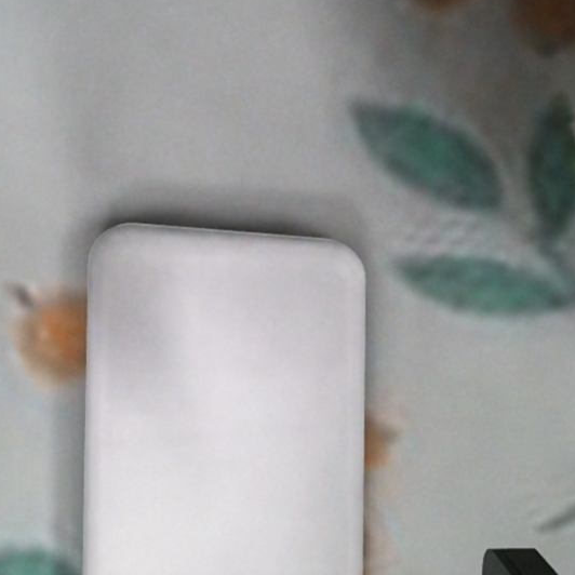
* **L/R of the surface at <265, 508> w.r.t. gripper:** right
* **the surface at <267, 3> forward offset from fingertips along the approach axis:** 9.6 cm
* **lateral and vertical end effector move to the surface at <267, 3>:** right: 1.6 cm and up: 10.9 cm
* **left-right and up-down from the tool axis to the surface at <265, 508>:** right: 1.4 cm and down: 1.4 cm
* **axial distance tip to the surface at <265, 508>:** 7.7 cm
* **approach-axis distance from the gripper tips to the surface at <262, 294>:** 7.7 cm
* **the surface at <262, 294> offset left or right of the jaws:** right: 1.3 cm
